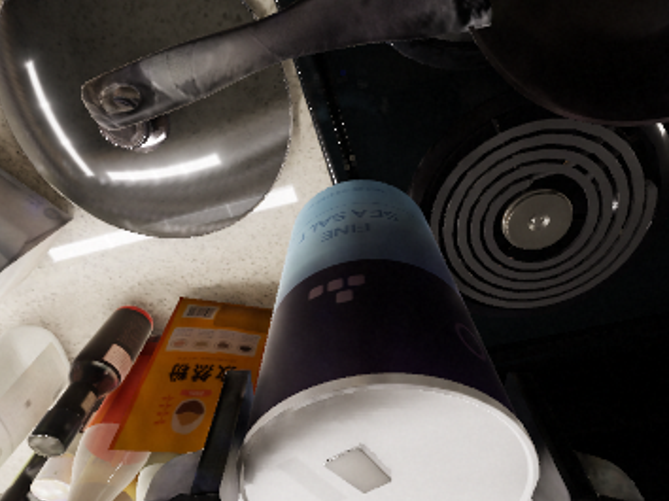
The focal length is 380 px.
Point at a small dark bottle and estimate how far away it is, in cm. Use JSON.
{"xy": [106, 358], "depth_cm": 38.6}
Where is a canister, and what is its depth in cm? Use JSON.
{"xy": [384, 411], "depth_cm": 9.5}
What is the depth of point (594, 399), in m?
0.368
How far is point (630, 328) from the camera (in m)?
0.392
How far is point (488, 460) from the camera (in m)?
0.103
